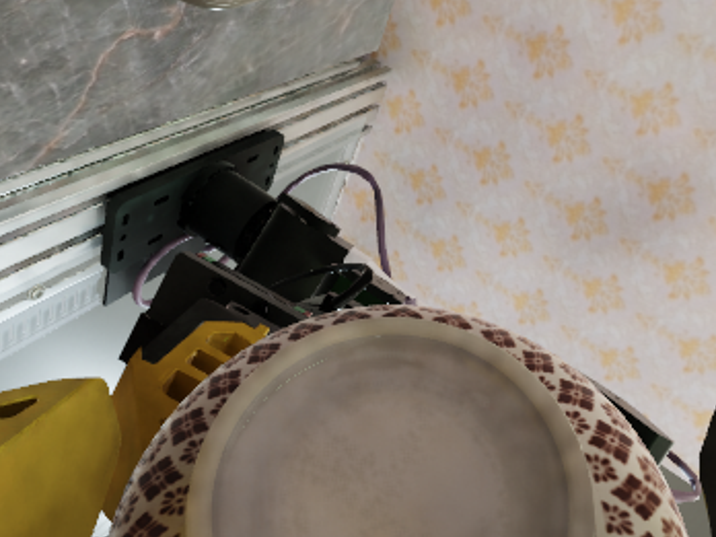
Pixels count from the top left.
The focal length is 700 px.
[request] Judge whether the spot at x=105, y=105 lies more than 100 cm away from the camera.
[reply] no
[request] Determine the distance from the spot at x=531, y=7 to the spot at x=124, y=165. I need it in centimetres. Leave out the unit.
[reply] 44
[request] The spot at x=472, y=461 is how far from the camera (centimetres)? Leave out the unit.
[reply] 10
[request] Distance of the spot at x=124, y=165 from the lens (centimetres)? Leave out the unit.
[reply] 52
